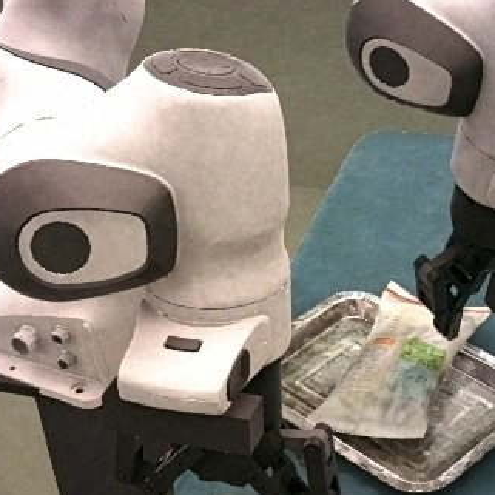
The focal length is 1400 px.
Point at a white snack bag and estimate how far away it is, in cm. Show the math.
Position in the image: (383, 387)
Edges: (362, 345), (440, 387)
Size in the image = √((440 − 362)² + (387 − 345)²) = 89 px
Real size ≈ 8.5 cm
Depth = focal length × real size ÷ size in the image = 1400 × 8.5 ÷ 89 = 133.7 cm
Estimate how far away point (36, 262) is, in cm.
75.7
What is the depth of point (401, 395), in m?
1.236
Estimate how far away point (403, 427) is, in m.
1.217
